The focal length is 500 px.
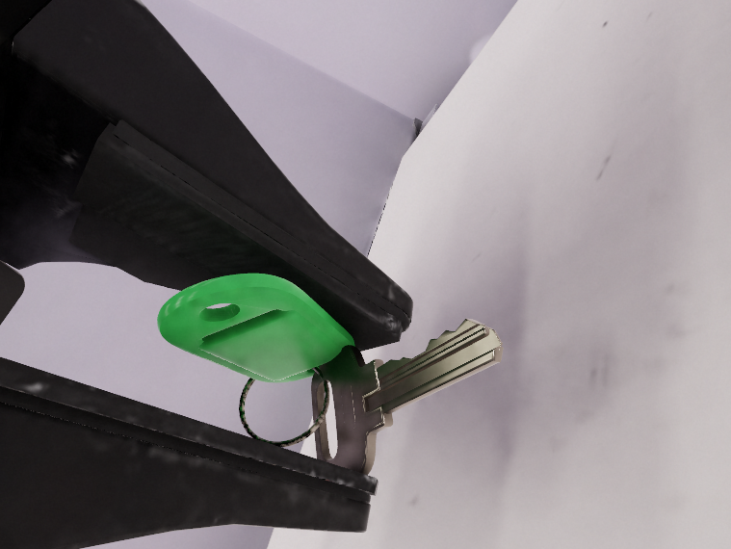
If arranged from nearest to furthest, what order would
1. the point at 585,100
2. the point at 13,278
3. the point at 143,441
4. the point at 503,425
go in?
1. the point at 143,441
2. the point at 503,425
3. the point at 585,100
4. the point at 13,278

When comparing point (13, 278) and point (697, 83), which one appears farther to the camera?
point (13, 278)

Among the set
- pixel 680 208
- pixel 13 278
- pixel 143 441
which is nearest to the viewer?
pixel 143 441

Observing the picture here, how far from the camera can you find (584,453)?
9.1 cm

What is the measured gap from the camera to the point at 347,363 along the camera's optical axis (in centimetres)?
9.9

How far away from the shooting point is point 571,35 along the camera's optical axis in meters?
0.176

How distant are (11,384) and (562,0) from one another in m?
0.226

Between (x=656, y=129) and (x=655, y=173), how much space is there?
0.013m

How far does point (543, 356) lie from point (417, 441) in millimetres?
61

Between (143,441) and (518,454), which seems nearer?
(143,441)

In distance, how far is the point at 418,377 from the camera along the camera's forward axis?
0.082 m

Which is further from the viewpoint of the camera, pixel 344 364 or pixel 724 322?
pixel 344 364

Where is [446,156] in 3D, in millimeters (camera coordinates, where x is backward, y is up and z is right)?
(-276, 66, 45)

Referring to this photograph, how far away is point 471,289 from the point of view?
0.552ft

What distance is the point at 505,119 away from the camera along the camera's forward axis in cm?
20.7

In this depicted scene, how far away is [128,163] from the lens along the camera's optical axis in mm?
75

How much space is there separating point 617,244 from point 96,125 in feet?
0.329

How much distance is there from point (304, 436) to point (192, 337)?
0.111ft

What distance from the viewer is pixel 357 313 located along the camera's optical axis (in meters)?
0.094

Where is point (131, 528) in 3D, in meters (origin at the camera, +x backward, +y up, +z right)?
(-0.064, -0.031, -0.028)

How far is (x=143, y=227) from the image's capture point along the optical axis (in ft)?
0.299

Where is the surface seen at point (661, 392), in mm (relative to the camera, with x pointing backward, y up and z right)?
(-80, -19, 48)

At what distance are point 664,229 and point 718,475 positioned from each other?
0.045 meters
